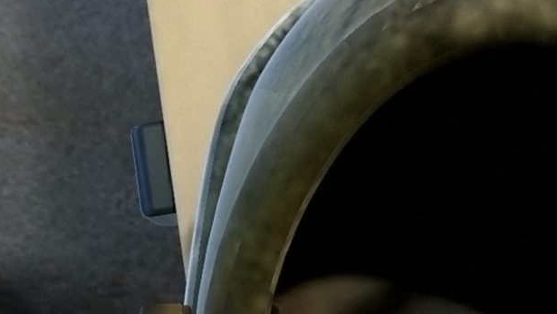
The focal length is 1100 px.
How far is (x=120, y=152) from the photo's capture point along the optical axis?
113.7 cm

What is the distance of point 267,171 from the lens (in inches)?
5.03

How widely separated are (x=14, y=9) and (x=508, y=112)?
3.384ft

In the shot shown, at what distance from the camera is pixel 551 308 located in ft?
0.60

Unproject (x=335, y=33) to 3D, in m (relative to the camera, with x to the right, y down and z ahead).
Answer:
(0.007, -0.014, 0.128)

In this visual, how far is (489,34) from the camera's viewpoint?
0.12 metres

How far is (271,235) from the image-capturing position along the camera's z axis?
0.427 ft

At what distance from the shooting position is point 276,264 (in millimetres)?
133

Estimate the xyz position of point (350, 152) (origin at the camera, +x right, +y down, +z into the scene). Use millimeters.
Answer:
(12, -1, 180)

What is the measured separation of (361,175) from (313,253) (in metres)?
0.01

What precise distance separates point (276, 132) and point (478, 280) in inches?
2.65

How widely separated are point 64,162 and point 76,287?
129 mm

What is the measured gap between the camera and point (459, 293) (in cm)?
18.1

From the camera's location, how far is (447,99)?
0.18 metres

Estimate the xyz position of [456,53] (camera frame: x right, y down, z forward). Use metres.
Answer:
(0.019, -0.011, 0.119)

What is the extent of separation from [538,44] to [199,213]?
0.08 m

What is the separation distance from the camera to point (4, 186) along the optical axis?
1.12 m
